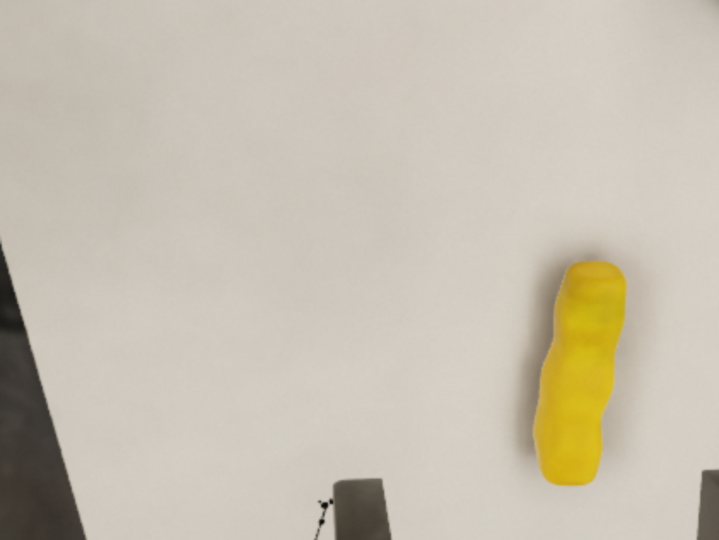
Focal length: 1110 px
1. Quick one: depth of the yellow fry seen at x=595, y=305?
Roughly 23 centimeters.
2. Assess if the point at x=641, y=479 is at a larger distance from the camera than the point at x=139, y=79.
Yes.
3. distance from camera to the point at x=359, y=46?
Roughly 21 centimeters.
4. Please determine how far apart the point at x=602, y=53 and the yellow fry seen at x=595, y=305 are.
Roughly 5 centimeters.
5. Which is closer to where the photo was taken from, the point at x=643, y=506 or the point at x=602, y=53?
The point at x=602, y=53.
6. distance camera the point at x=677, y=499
Roughly 27 centimeters.
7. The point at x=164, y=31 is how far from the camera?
Roughly 21 centimeters.
